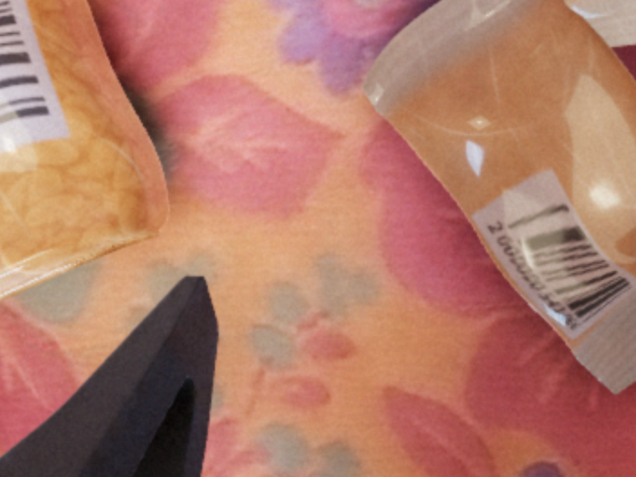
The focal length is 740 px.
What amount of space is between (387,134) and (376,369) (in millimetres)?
51

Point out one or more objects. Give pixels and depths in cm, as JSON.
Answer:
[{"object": "small brown snack pack", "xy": [573, 154], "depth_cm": 13.1}]

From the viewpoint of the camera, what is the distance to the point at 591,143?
13.0cm

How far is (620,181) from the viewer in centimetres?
13.0

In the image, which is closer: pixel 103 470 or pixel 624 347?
pixel 103 470

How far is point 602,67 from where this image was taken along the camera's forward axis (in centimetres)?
12.6

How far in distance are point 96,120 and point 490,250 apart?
7.5 cm

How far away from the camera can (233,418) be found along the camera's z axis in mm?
170

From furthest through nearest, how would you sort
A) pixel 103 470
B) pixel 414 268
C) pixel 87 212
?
1. pixel 414 268
2. pixel 87 212
3. pixel 103 470

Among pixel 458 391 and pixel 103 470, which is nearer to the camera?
pixel 103 470

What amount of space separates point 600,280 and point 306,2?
3.06 inches

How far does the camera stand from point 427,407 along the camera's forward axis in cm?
16.3

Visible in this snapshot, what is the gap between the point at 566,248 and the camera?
0.442ft

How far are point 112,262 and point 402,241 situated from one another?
62 mm

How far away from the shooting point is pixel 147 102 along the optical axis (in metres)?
0.16

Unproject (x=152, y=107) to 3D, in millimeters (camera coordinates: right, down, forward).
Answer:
(-34, -27, 157)

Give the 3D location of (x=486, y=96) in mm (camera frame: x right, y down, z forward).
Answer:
(30, -25, 127)

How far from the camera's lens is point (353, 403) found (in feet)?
0.54
